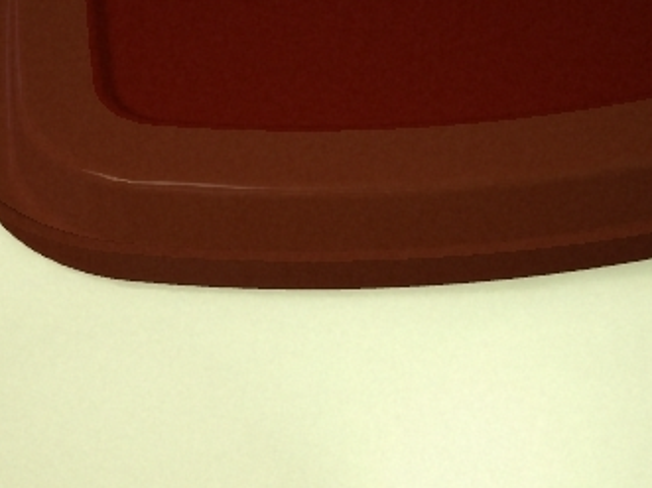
| sensor-to-surface at (x=534, y=284) distance | 21.9 centimeters |
| the surface at (x=160, y=345) depth (from camera) | 20.9 centimeters |
| depth to the surface at (x=247, y=483) | 19.3 centimeters |
| the surface at (x=310, y=304) depth from viewpoint | 21.5 centimeters |
